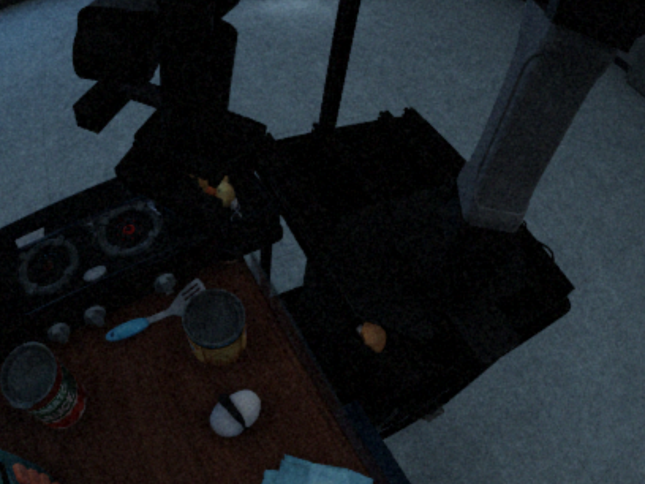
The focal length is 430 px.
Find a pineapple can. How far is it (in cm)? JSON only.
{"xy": [223, 336], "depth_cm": 41.2}
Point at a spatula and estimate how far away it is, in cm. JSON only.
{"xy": [133, 326], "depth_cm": 44.2}
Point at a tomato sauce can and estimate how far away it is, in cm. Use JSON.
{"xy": [64, 405], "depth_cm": 34.6}
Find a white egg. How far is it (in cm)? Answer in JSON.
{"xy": [226, 410], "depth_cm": 38.2}
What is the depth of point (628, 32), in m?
0.18
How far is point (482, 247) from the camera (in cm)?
37.3
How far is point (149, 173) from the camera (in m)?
0.34
